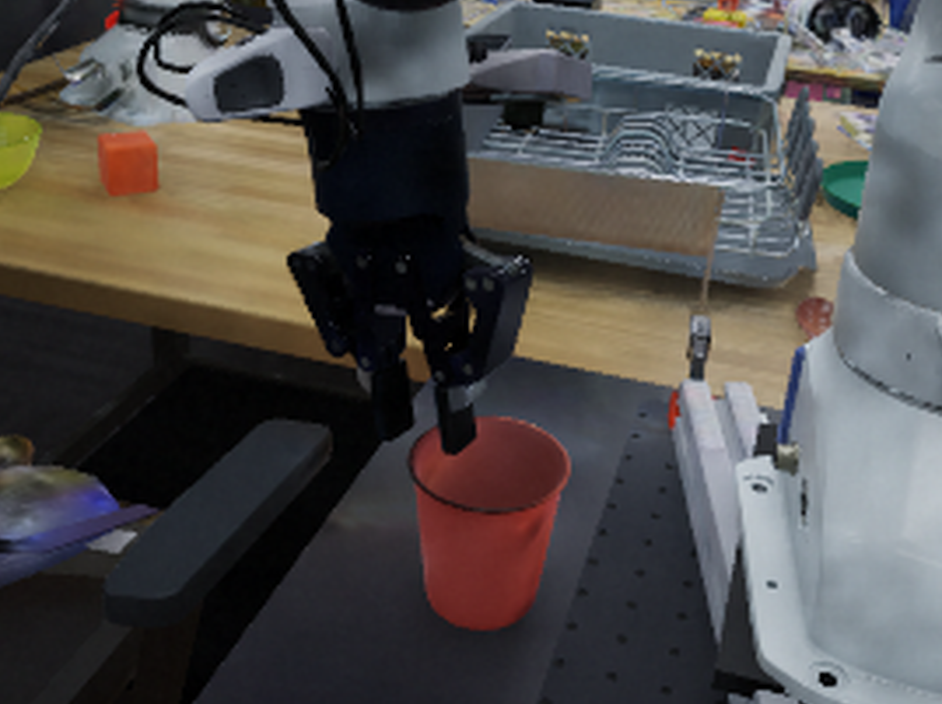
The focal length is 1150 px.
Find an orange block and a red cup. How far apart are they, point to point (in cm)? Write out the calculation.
Orange block: at (131, 173), depth: about 118.4 cm
Red cup: at (485, 558), depth: about 55.1 cm
Gap across the image: about 42.9 cm
Depth gap = 118.4 - 55.1 = 63.3 cm
Straight-line distance = sqrt(gap across the image^2 + depth gap^2) = sqrt(42.9^2 + 63.3^2) = 76.5 cm
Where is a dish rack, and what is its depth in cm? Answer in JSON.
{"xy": [516, 169], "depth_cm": 101.4}
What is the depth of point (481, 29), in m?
1.466
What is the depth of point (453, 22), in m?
0.519
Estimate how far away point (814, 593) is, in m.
0.488
